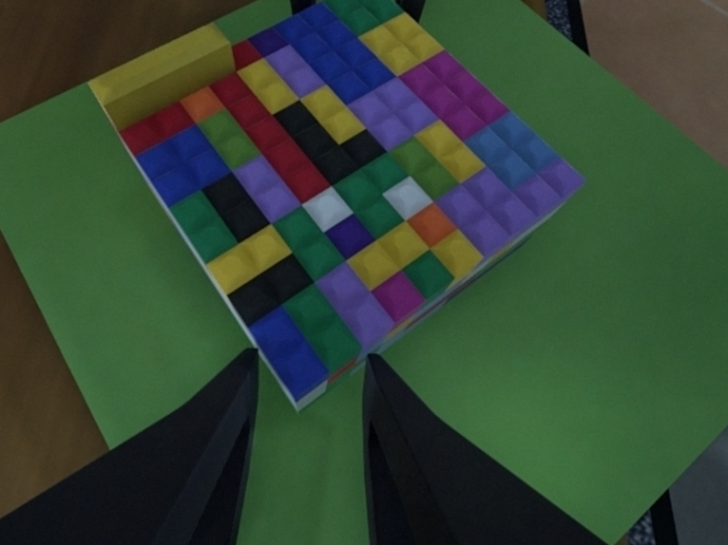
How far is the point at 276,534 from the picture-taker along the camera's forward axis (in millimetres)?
120

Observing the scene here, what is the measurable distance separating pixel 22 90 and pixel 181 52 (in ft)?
0.415

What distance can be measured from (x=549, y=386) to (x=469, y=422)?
0.078 ft

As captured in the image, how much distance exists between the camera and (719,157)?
78.8 centimetres

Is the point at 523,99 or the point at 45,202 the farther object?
the point at 523,99

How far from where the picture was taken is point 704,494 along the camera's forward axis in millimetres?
426

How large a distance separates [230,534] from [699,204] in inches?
6.31

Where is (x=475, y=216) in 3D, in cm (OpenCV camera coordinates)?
(2.4, -1.3, 11.0)

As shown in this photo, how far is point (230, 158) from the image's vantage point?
107mm

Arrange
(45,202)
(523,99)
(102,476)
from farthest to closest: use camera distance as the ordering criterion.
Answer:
1. (523,99)
2. (45,202)
3. (102,476)

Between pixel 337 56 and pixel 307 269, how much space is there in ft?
0.188

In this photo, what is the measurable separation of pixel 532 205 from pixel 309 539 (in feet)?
0.299

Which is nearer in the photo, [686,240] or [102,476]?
[102,476]

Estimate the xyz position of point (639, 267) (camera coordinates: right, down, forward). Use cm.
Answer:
(7.9, -0.3, 15.3)

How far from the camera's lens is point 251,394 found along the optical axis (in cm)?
10.3

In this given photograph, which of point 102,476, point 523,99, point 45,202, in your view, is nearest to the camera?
point 102,476

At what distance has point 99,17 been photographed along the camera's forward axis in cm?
19.8

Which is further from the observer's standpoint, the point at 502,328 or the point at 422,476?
the point at 502,328

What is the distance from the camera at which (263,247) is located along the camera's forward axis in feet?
0.330

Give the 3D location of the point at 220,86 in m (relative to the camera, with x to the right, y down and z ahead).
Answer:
(-0.035, -0.045, 0.113)

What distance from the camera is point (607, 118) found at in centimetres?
17.1

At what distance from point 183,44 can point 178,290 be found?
2.58 inches

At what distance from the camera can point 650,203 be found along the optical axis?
0.528 feet
